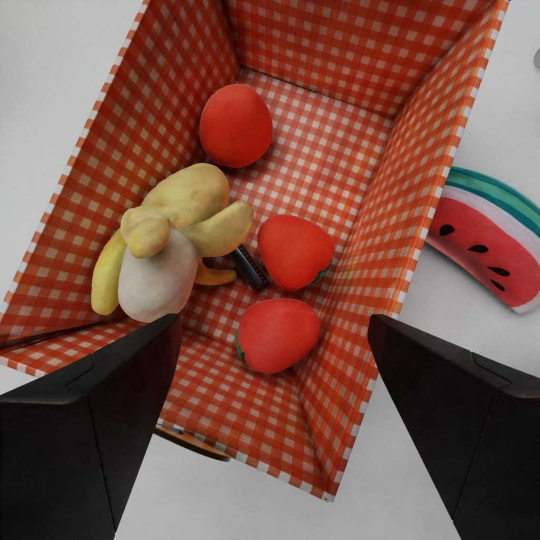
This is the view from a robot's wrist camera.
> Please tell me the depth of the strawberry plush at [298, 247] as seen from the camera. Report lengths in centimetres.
approx. 18.6 centimetres
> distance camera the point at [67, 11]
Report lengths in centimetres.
approx. 27.9 centimetres
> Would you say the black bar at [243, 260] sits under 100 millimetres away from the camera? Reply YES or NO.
NO
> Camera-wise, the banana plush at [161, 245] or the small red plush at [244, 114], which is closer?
the banana plush
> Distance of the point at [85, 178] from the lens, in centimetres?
approx. 16.1 centimetres
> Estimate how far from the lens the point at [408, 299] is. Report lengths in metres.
approx. 0.234 metres
